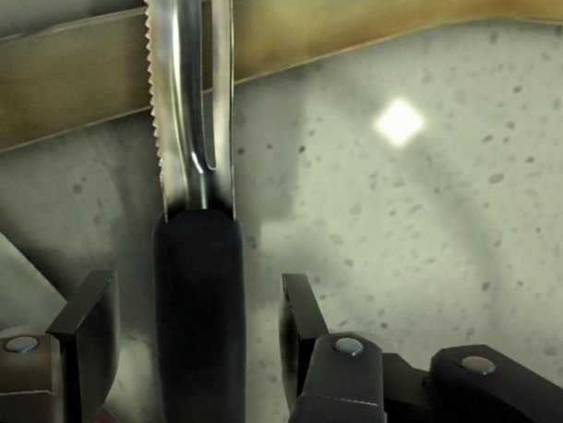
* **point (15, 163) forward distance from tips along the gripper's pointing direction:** 0.9 in.
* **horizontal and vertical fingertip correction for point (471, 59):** Right 2.8 in / up 2.4 in.
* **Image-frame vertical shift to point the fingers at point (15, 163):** Up.
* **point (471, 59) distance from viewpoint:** 5.8 in.
